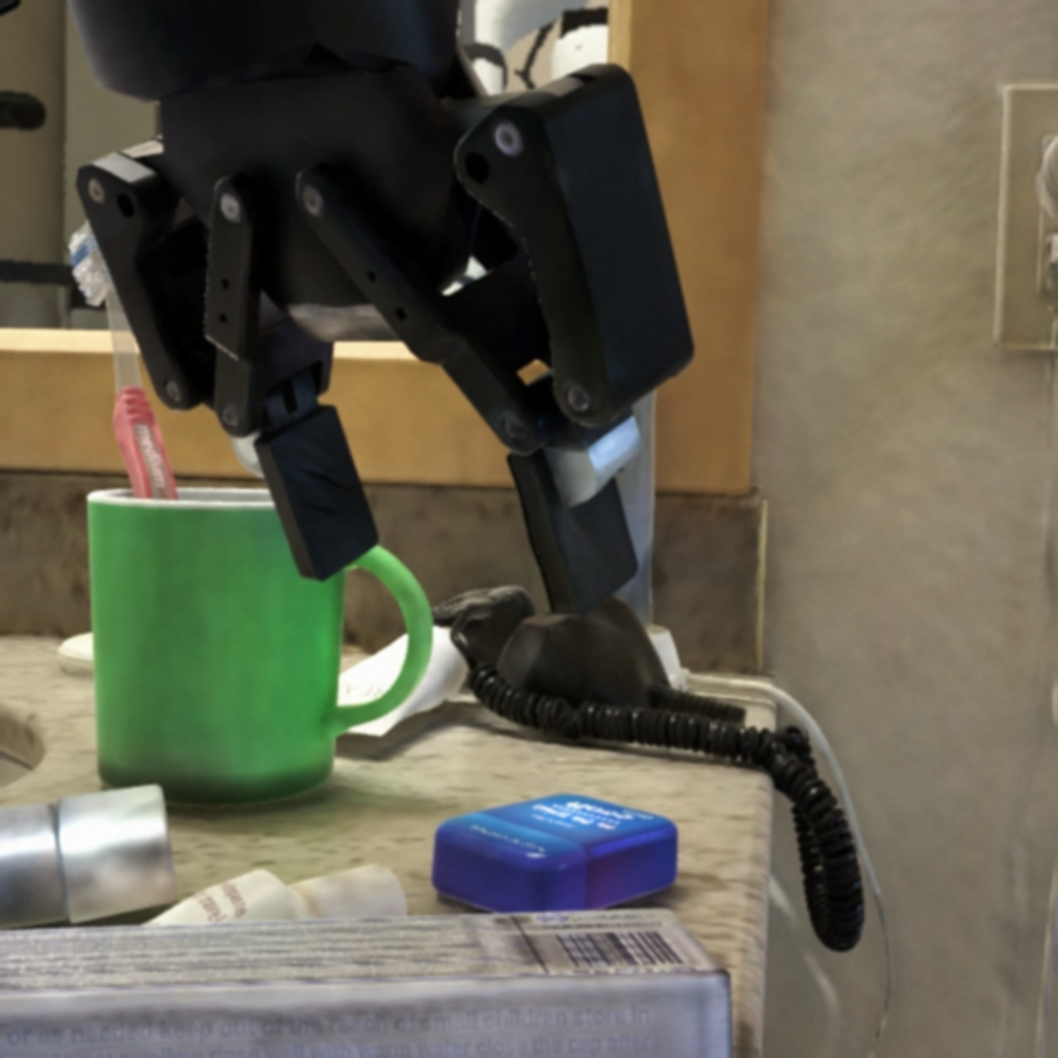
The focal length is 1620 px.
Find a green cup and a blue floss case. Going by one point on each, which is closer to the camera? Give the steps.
Green cup: at (252, 645), depth ≈ 45.1 cm
Blue floss case: at (506, 843), depth ≈ 36.7 cm
Compare the depths: 36.7 < 45.1
Answer: blue floss case
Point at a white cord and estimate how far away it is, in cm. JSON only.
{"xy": [741, 685], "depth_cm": 65.1}
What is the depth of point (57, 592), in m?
0.765
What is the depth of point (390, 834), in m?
0.436
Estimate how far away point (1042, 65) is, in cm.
69.8
